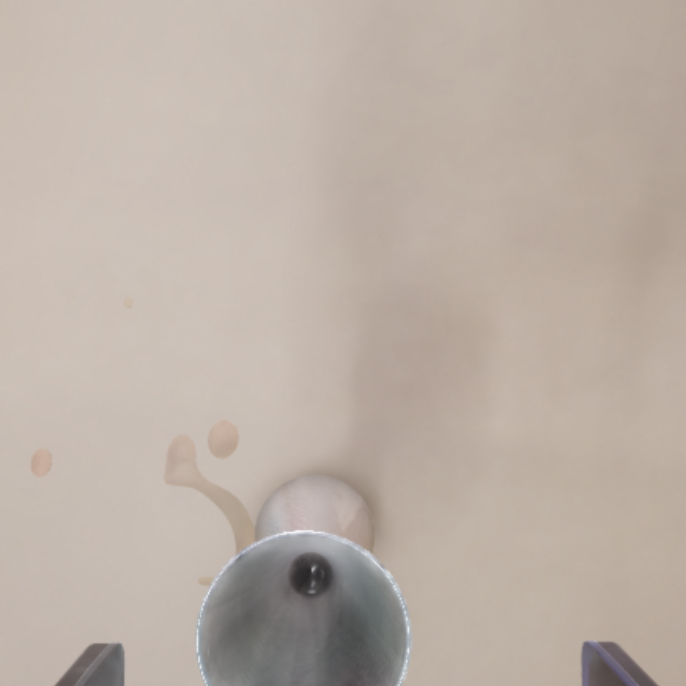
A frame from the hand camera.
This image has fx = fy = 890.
Of the pair point (339, 381) and point (332, 639), the one farther out is point (339, 381).
Of the silver metal jigger at (260, 645) and point (430, 406), the camera is farther from point (430, 406).
Measured point to point, point (430, 406) and the silver metal jigger at (260, 645) are 11.7 cm apart.
The direct distance between point (494, 510) and point (339, 381) works out to 7.1 cm.
From where the picture was taken, point (309, 62) is about 31.7 cm away.
